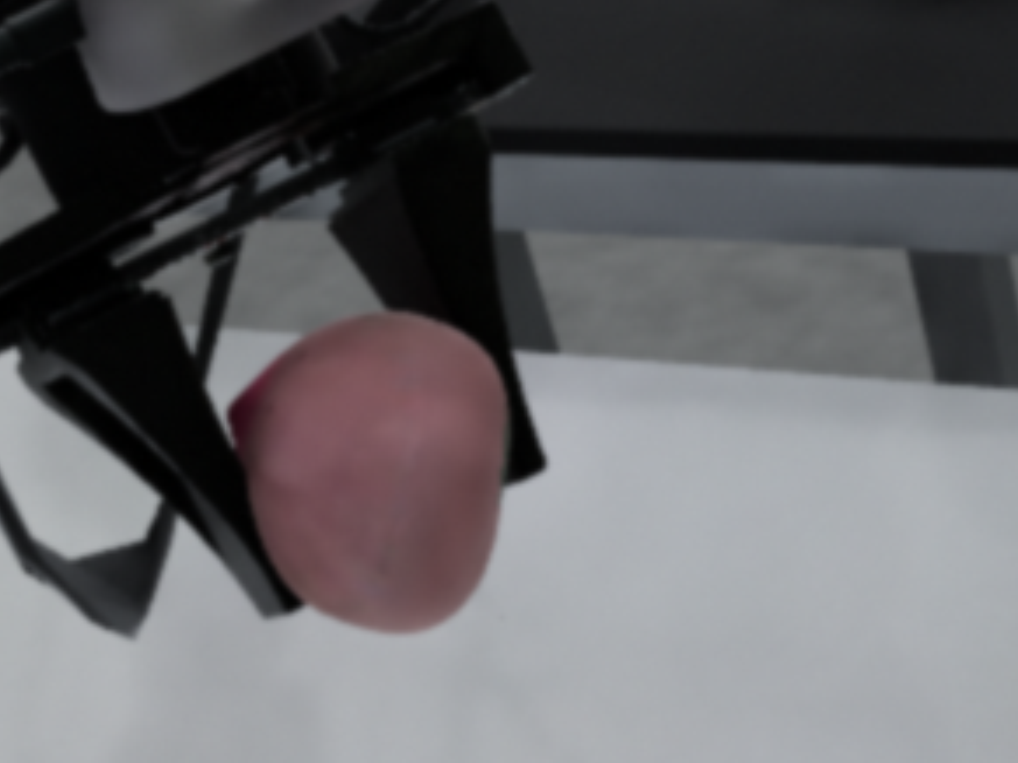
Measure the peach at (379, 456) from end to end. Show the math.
True size ~ 6.4 cm
Edges: (341, 318), (428, 629)
Apparent size = sqrt((428 - 341)**2 + (629 - 318)**2) = 323 px
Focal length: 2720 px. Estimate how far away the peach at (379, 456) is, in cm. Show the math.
Distance from the camera = focal length * true size / apparent size = 2720 * 6.4 / 323 = 53.9 cm
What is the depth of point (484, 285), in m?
0.56
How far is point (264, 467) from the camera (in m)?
0.53
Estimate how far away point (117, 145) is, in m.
0.54
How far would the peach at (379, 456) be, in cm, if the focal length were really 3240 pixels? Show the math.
Distance from the camera = focal length * true size / apparent size = 3240 * 6.4 / 323 = 64.2 cm
